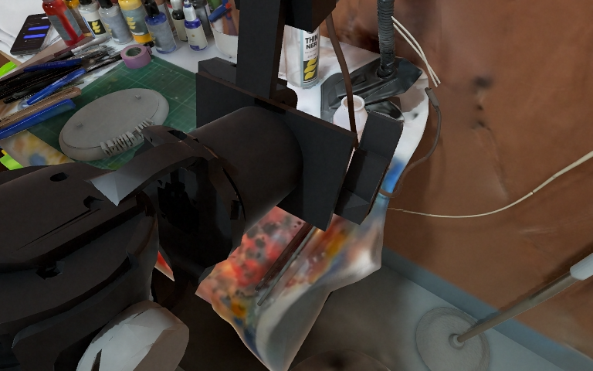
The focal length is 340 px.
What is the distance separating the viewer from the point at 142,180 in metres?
0.103

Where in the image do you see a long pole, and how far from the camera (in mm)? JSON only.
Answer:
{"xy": [444, 327], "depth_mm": 949}

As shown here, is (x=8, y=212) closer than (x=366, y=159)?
Yes

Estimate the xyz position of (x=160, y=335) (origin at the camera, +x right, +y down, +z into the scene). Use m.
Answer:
(-0.038, 0.041, 0.094)

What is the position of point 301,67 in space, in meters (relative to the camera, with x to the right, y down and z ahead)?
(0.007, -0.168, 0.484)

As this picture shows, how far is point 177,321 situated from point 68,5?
2.230ft

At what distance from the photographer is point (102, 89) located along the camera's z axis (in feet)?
1.735

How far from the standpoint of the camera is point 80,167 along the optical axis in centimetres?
10.7

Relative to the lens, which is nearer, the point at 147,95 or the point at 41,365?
the point at 41,365

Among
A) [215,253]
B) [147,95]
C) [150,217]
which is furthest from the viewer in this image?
[147,95]

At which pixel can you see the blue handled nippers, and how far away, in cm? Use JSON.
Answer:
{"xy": [47, 91], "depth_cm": 51.8}

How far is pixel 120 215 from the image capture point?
0.100 m

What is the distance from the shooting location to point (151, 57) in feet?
1.878

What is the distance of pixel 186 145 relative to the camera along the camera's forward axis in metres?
0.124

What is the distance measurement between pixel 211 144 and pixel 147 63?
496mm

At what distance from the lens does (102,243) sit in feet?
0.310

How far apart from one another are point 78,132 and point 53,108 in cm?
7.2

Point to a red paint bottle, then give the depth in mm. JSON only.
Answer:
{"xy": [60, 18], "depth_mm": 559}

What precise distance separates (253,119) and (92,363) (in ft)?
0.397

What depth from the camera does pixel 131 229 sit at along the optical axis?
0.101 metres
